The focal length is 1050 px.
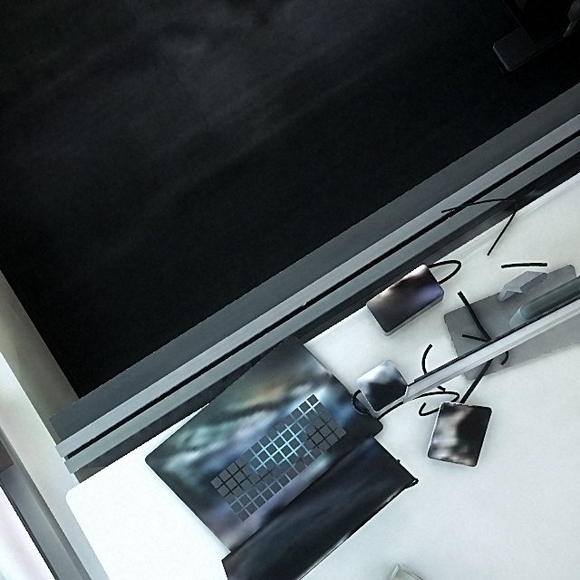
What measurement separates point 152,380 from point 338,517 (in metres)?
0.559

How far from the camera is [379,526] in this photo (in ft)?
6.135

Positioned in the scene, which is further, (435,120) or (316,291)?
(435,120)

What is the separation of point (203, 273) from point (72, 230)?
0.371 meters

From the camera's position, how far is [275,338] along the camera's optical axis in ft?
6.798

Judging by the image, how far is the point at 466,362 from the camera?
1577 millimetres

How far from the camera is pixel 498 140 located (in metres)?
2.121

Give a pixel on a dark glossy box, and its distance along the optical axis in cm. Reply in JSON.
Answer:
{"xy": [420, 294], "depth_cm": 185.7}

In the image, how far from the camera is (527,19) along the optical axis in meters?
2.605

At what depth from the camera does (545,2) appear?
260.7 cm

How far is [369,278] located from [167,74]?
1038 millimetres

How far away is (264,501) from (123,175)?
119.5 cm

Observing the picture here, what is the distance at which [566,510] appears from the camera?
184.7 centimetres

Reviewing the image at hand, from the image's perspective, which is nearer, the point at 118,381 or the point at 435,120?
the point at 118,381

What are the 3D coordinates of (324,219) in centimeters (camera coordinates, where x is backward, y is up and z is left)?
(-271.3, 18.2, -9.0)

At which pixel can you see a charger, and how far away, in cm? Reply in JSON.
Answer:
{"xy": [468, 421], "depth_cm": 183.7}

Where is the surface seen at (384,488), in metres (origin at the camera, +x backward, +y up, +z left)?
(-1.703, -0.323, -0.154)

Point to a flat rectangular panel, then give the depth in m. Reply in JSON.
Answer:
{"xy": [554, 312], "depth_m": 1.477}

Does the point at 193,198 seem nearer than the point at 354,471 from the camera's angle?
No

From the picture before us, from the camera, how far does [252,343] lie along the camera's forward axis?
207.5cm

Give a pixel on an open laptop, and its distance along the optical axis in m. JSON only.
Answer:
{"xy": [279, 420], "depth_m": 1.896}
